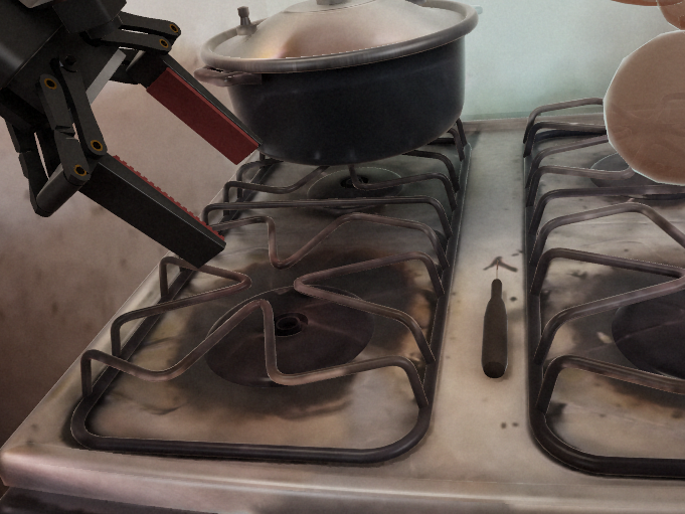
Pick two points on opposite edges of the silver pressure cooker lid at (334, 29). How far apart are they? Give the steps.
Physical size: about 24.2 cm
Endpoints: (200, 50), (475, 9)
Size in pixels = sqrt((475 - 200)^2 + (50 - 9)^2) = 278 px
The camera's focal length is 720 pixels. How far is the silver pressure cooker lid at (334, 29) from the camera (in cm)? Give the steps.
Depth = focal length * physical size / size in pixels = 720 * 24.2 / 278 = 62.7 cm
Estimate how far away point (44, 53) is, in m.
0.341
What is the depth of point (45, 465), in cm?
38.1
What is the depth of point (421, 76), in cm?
58.0
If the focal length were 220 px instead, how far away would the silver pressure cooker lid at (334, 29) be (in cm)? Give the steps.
Depth = focal length * physical size / size in pixels = 220 * 24.2 / 278 = 19.2 cm
